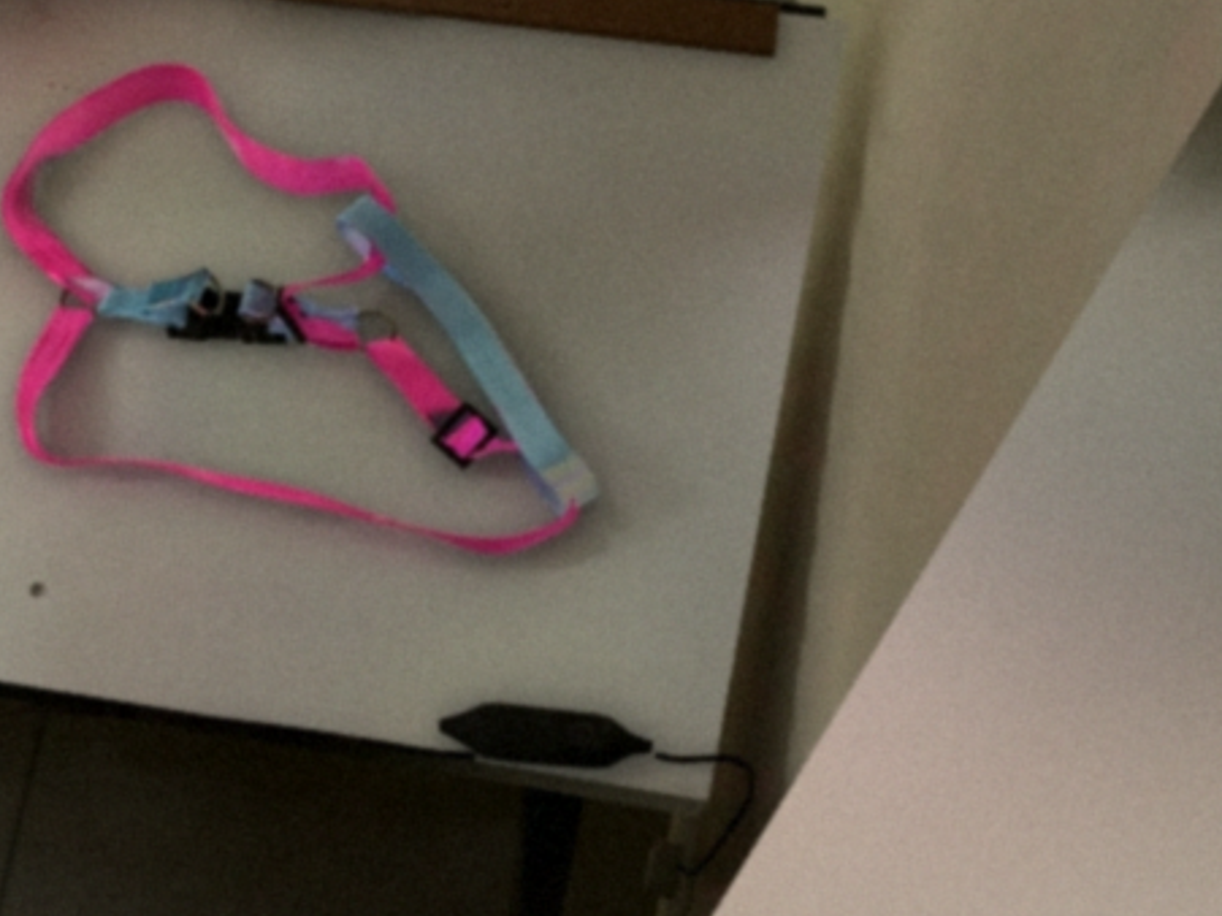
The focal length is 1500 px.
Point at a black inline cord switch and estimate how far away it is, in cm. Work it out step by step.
Pixel: (518, 727)
Edge pixels: (439, 724), (652, 748)
Apparent span = sqrt((652 - 439)^2 + (748 - 724)^2) = 214 px
Actual span: about 9.1 cm
Distance from the camera = focal length * actual span / apparent span = 1500 * 9.1 / 214 = 63.8 cm
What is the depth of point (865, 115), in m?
0.820
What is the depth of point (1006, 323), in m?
0.394
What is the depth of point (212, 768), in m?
1.413
